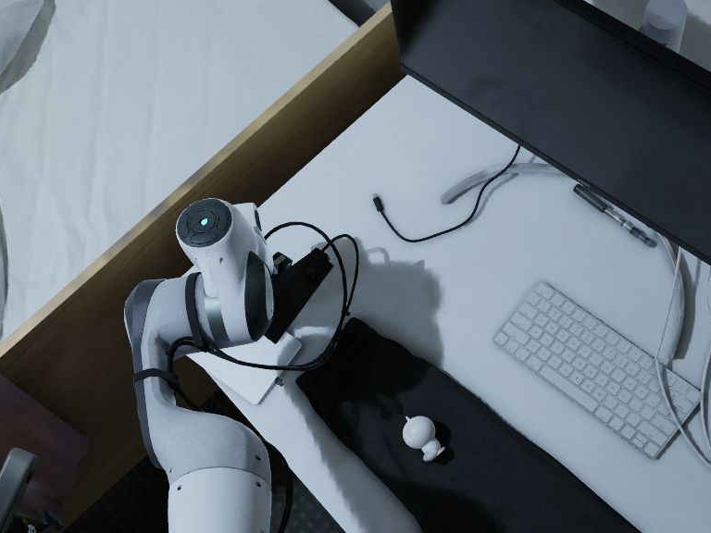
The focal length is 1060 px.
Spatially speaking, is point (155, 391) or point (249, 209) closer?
point (155, 391)

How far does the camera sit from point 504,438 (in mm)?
1466

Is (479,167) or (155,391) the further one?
(479,167)

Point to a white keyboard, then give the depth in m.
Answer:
[635, 397], 1.465 m

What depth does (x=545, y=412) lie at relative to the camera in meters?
1.488

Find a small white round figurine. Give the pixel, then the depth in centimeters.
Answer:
(426, 440), 144.7 centimeters

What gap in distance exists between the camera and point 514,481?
1.446 m

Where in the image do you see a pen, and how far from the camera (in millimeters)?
(577, 188), 1574 millimeters

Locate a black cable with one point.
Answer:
(377, 204)

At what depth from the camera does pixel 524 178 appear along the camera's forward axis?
1.610 metres

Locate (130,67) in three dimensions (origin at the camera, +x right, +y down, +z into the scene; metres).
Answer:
(-0.451, -0.401, 2.131)

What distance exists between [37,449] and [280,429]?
55.3cm

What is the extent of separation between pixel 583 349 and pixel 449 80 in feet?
1.390

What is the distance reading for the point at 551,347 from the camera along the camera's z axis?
1509mm

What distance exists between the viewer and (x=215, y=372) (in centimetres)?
158.5

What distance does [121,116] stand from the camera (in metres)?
2.097

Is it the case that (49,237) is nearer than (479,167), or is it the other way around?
(479,167)

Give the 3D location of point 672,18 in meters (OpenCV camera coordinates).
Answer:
(0.353, -0.277, 1.182)

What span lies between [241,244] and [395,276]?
36.6 centimetres

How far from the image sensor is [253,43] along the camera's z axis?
2.104 metres

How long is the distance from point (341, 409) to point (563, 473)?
1.055 ft
